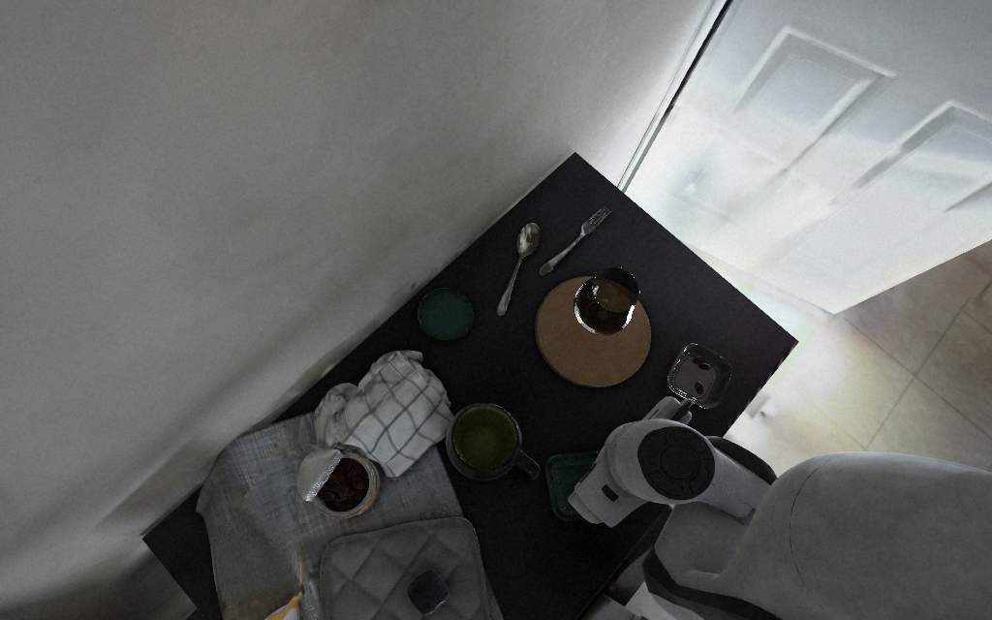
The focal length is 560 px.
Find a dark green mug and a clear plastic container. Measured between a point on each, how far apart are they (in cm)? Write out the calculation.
Dark green mug: at (471, 436), depth ≈ 82.1 cm
Clear plastic container: at (713, 387), depth ≈ 87.5 cm
Gap in the image plane ≈ 38.4 cm
Depth gap = 87.5 - 82.1 = 5.4 cm
Total distance = √(gap in the image plane² + depth gap²) = √(38.4² + 5.4²) = 38.8 cm
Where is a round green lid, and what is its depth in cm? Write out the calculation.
Location: (438, 311)
Opposite edges: (426, 295), (464, 334)
Apparent span = √((464 - 426)² + (334 - 295)²) = 54 px
Real span ≈ 9.0 cm
Depth = focal length · real span / apparent span = 560 · 9.0 / 54 = 93.3 cm
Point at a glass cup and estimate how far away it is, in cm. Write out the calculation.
Location: (619, 298)
Opposite edges: (582, 326), (632, 276)
Apparent span = √((632 - 582)² + (326 - 276)²) = 71 px
Real span ≈ 10.7 cm
Depth = focal length · real span / apparent span = 560 · 10.7 / 71 = 84.4 cm
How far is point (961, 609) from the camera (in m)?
0.244
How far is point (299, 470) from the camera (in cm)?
73.6
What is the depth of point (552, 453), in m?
0.828
